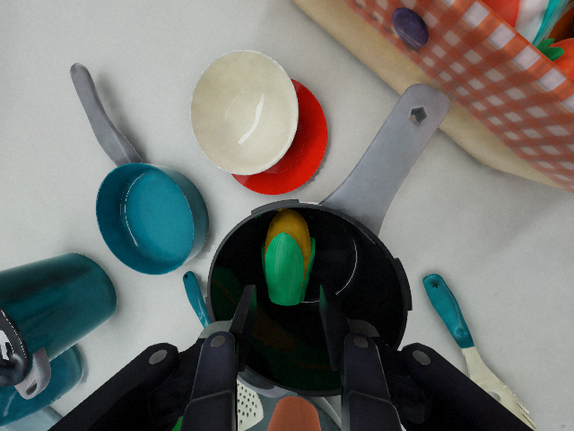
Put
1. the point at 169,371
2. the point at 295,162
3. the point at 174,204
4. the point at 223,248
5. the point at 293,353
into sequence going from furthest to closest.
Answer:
the point at 174,204
the point at 295,162
the point at 293,353
the point at 223,248
the point at 169,371

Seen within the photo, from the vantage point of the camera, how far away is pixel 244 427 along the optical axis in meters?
0.170

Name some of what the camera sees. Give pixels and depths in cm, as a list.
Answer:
- toy corn cob [291,283]: 14.4 cm
- teal pot [68,311]: 19.8 cm
- pasta server [489,379]: 17.6 cm
- teal frying pan [154,224]: 21.0 cm
- cream bowl [243,93]: 15.6 cm

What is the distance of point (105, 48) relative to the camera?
0.182 meters

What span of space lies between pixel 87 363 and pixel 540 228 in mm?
574

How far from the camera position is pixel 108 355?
0.275 meters

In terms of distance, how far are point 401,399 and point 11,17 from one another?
1.442 feet

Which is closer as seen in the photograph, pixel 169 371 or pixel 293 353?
pixel 169 371

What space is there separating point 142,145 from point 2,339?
212mm

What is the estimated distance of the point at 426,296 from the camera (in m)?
0.176

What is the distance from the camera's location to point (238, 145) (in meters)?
0.168

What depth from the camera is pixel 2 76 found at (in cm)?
20.9

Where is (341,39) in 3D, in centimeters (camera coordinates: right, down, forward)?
(4.1, -13.2, 13.9)

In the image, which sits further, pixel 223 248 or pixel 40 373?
pixel 40 373

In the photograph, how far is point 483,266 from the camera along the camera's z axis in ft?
0.533

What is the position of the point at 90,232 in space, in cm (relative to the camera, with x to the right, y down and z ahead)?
(-24.7, 2.1, 23.3)

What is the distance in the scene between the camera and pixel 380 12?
0.277ft

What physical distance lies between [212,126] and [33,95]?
232 mm
